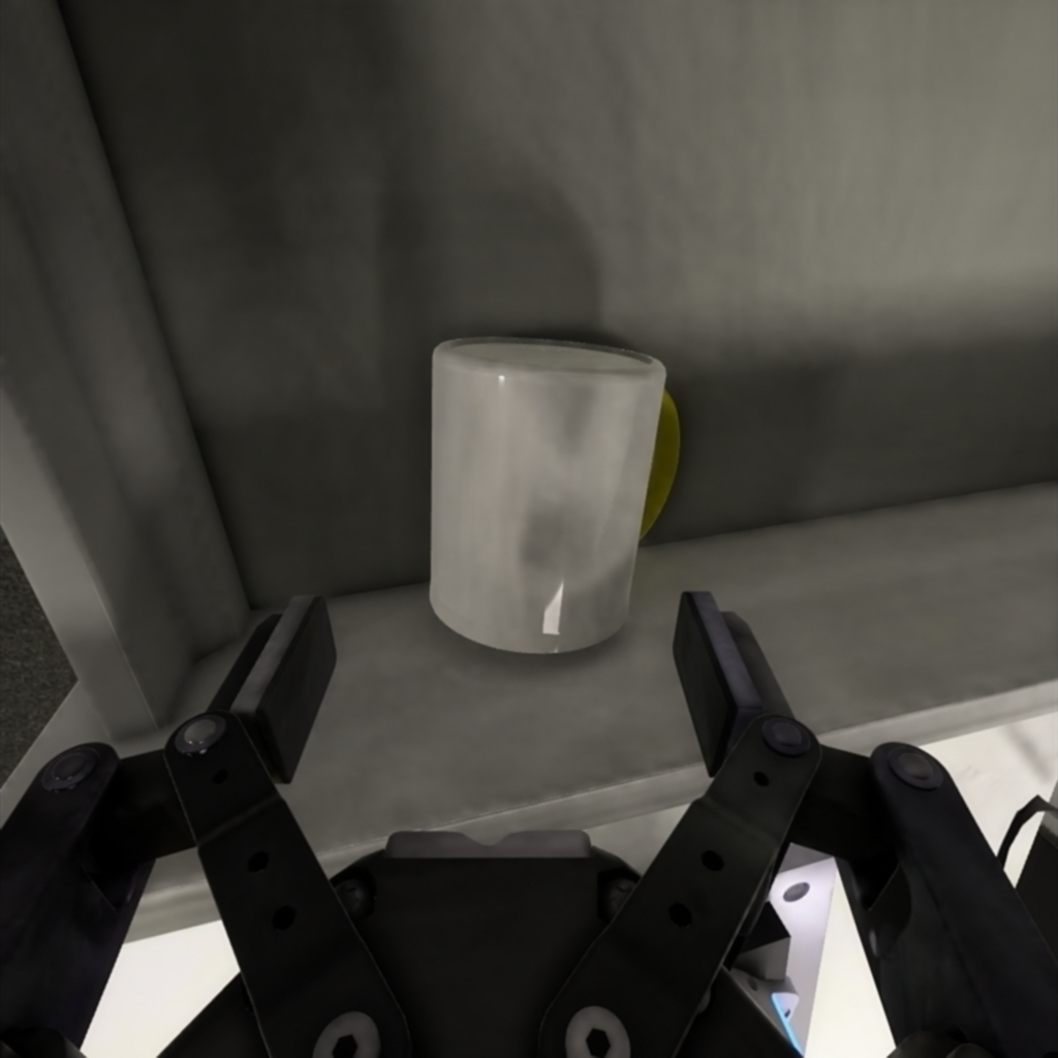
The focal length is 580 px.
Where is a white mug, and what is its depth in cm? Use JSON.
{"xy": [506, 425], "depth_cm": 17.4}
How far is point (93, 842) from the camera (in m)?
0.094
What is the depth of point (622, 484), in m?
0.189
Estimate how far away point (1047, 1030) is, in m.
0.065
